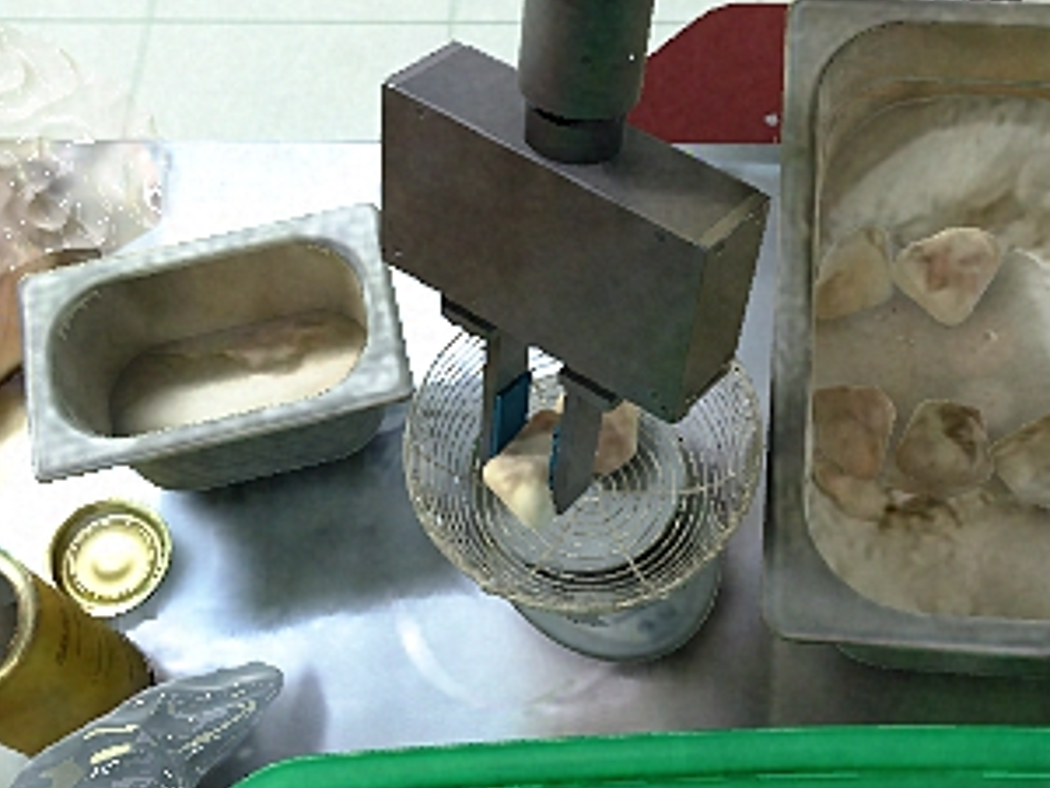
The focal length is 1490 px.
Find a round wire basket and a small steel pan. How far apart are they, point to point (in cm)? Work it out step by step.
Round wire basket: pixel (428, 523), depth ≈ 67.5 cm
Small steel pan: pixel (110, 341), depth ≈ 75.2 cm
Difference in the image plane ≈ 19.3 cm
Depth difference = 75.2 − 67.5 = 7.7 cm
Straight-line distance = √(difference in the image plane² + depth difference²) = √(19.3² + 7.7²) = 20.8 cm
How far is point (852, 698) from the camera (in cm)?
73.0
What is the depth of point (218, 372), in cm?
76.8
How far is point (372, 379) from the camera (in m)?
0.70
